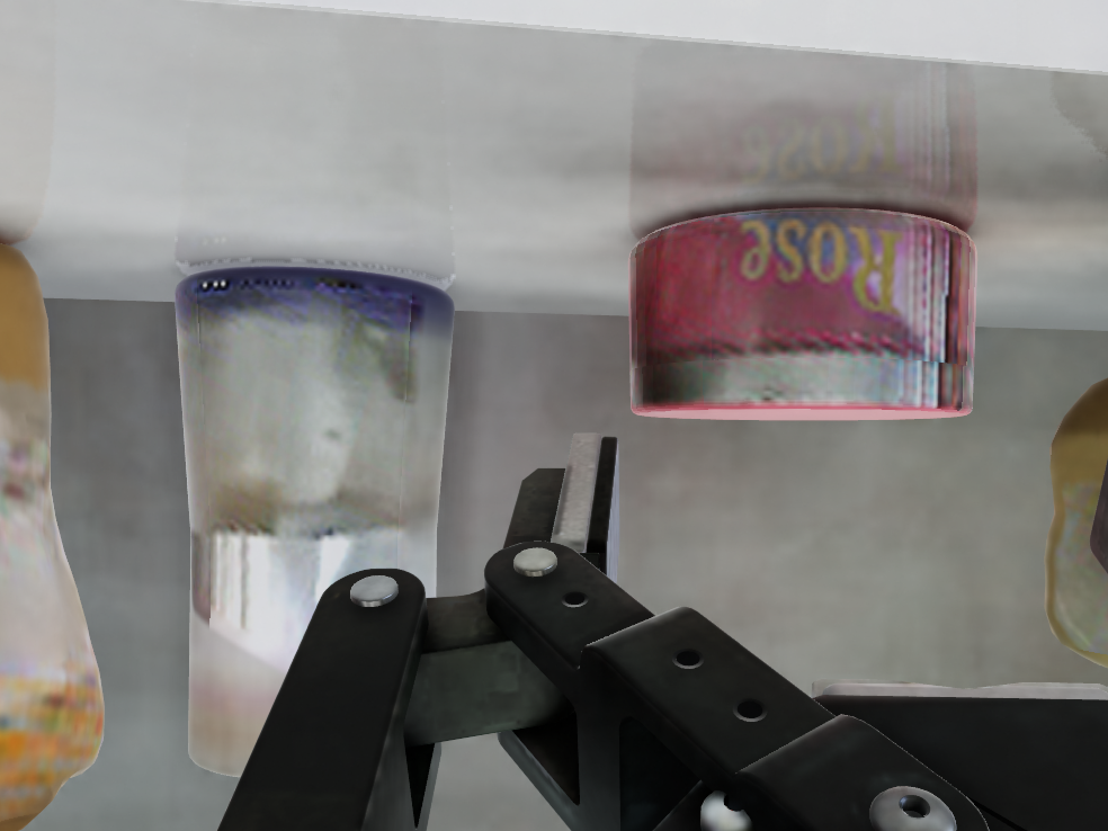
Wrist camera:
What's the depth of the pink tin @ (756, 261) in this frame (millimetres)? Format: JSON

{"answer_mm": 159}

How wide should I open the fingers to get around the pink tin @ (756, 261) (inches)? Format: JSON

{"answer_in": 1.0}

